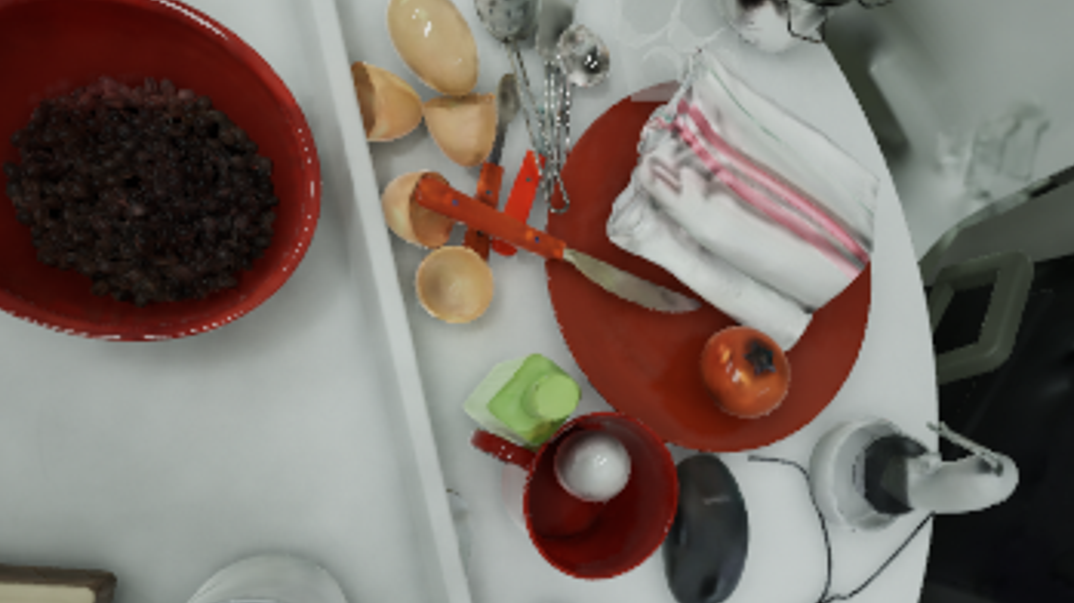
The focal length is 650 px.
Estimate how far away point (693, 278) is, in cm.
42.5
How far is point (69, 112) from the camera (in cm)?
31.6
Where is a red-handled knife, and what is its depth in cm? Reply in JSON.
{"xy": [475, 216], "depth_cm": 37.2}
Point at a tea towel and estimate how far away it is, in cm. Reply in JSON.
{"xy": [635, 226], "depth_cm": 41.3}
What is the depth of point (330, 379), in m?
0.373
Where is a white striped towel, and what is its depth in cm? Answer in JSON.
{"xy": [770, 210], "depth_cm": 39.7}
